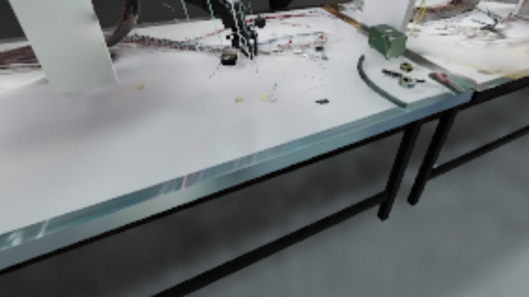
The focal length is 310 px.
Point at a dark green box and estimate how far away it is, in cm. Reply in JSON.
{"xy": [386, 45], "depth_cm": 113.9}
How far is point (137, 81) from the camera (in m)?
0.924
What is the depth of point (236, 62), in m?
1.044
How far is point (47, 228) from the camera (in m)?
0.529
